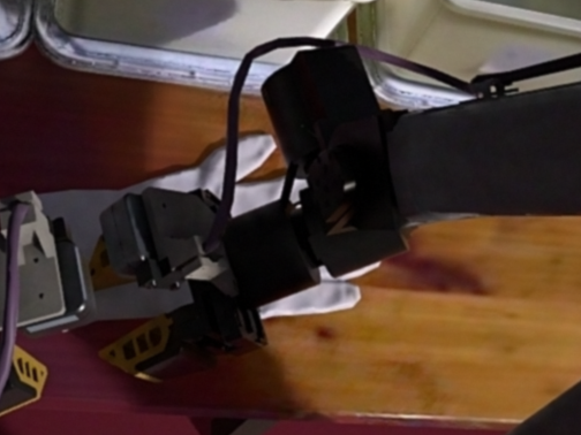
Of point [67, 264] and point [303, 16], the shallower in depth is point [67, 264].
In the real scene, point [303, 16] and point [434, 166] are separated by 271 millimeters, point to point.
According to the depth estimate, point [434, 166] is 493 millimeters from the camera.
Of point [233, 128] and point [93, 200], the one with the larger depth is point [93, 200].
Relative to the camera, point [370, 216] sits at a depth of 543 millimeters.
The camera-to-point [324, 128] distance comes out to 596 millimeters.
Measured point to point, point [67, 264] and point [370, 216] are 160 millimeters apart.
